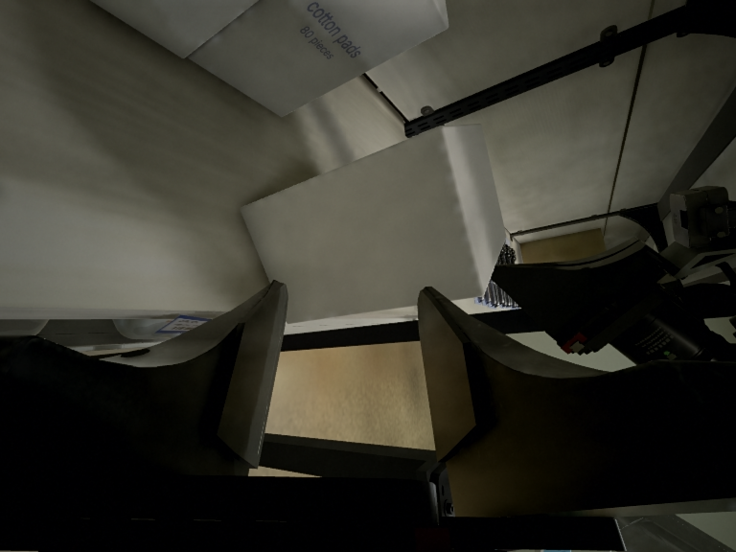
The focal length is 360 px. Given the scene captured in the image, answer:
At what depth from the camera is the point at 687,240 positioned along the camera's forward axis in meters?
0.278

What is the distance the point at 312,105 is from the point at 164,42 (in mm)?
150

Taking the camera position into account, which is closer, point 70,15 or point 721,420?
point 721,420

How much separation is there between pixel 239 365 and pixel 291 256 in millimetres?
149

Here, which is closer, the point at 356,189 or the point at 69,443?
the point at 69,443

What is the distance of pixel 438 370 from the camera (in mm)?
118

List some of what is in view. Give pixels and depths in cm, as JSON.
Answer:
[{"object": "white box", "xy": [402, 240], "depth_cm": 19.7}]

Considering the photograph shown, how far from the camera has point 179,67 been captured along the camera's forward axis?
21.7 cm

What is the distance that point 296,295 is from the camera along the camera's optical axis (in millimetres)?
245

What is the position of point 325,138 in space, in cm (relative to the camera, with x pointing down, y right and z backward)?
(-13.4, -4.3, -34.8)

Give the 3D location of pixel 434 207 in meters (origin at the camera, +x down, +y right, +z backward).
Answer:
(-0.035, 0.033, -0.183)

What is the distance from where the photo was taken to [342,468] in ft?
1.729

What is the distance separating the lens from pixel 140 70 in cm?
19.5

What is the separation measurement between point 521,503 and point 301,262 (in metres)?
0.187

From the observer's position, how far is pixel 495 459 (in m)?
0.079

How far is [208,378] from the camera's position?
78 millimetres

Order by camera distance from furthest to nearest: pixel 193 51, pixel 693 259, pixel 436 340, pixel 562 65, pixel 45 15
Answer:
pixel 562 65 > pixel 693 259 > pixel 193 51 > pixel 45 15 > pixel 436 340

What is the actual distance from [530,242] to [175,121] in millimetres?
1468
